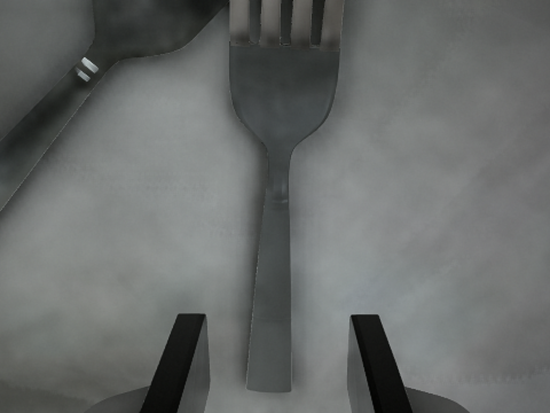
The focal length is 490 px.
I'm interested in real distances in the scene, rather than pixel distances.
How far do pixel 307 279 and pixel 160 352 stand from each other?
0.227 ft

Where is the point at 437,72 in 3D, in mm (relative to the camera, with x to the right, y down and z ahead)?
(44, -36, 130)

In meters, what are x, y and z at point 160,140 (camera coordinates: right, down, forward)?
(-0.032, -0.019, 0.138)

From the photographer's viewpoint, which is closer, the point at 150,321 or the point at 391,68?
the point at 391,68

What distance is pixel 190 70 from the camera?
0.127 metres

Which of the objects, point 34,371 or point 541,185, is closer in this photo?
point 541,185

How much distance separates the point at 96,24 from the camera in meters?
0.112

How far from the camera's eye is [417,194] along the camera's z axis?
0.154 m

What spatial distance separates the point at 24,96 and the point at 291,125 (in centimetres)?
7.0

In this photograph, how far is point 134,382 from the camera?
20.6 centimetres

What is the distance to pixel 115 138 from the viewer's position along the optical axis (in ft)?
0.451

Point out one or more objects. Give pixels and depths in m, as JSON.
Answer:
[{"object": "fork", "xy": [276, 75], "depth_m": 0.125}]

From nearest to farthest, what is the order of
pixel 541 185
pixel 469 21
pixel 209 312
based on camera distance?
pixel 469 21 < pixel 541 185 < pixel 209 312

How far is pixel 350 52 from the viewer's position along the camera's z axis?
0.412ft

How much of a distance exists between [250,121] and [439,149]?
0.058 metres

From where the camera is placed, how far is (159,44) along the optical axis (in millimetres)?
117

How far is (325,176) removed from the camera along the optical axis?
148 mm

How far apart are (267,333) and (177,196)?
6.2 cm
